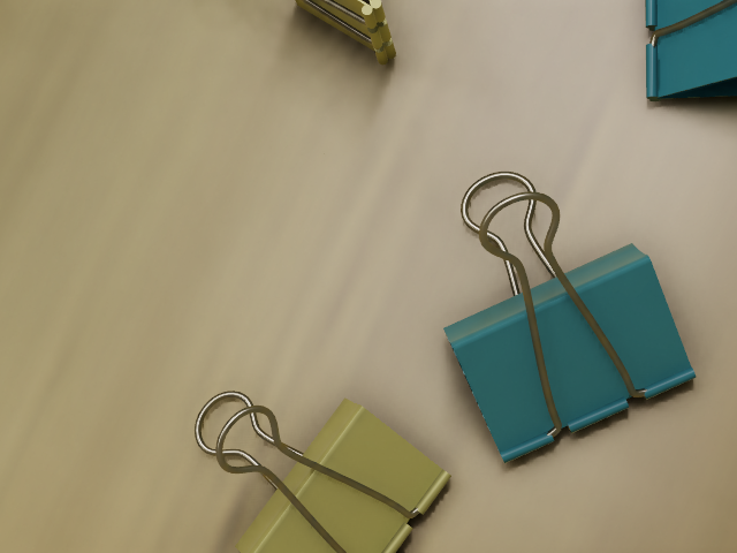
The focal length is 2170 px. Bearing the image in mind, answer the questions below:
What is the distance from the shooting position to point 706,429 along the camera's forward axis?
457 millimetres

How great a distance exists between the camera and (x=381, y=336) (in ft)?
1.534

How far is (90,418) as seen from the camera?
471 mm

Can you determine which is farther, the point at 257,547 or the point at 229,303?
the point at 229,303

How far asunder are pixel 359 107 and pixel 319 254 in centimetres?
3.4

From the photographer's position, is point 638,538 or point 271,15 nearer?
point 638,538

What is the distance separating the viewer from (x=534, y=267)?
467mm

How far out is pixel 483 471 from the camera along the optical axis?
1.510ft

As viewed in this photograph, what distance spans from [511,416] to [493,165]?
5.7 cm

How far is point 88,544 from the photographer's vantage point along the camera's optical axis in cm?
46.5

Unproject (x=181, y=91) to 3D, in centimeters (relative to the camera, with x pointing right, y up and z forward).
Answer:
(-4.2, 4.1, 48.2)

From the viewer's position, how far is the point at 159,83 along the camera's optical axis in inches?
19.03

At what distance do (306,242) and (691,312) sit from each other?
3.31 inches

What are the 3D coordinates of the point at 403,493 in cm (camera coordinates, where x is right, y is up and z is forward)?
(0.7, -4.5, 45.4)

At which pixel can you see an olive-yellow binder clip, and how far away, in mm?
(333,506), 447 mm

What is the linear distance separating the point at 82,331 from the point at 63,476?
0.032 meters

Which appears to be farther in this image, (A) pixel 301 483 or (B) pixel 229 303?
(B) pixel 229 303

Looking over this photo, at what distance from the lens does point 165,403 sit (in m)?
0.470
